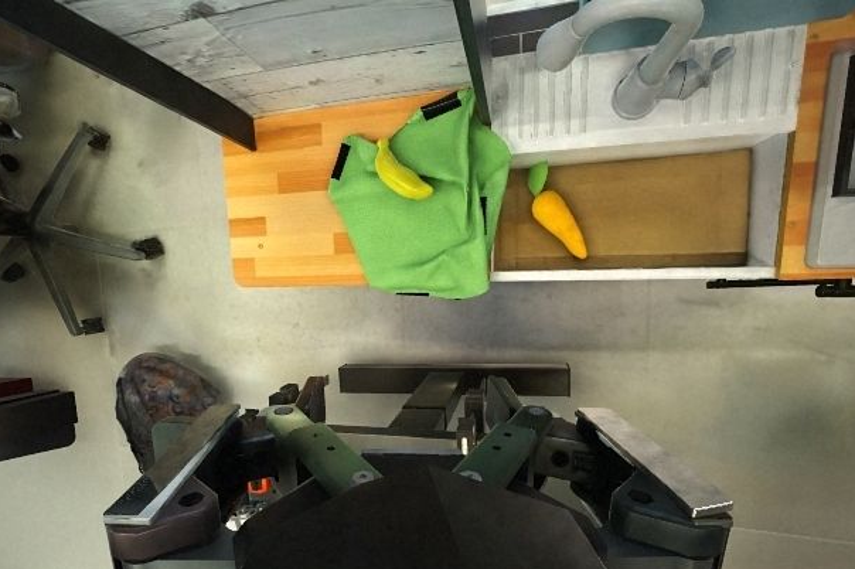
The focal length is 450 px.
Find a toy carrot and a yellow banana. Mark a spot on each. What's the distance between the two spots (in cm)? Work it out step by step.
Toy carrot: at (551, 211), depth ≈ 61.3 cm
Yellow banana: at (416, 187), depth ≈ 56.3 cm
Difference in the image plane ≈ 18.9 cm
Depth difference = 61.3 - 56.3 = 5.0 cm
Straight-line distance = √(difference in the image plane² + depth difference²) = √(18.9² + 5.0²) = 19.6 cm
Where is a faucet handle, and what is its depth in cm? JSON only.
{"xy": [704, 78], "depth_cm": 45.6}
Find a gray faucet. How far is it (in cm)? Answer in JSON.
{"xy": [555, 47], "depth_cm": 39.5}
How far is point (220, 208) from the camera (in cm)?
133.5
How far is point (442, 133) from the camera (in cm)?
57.7
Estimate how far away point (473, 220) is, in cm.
57.6
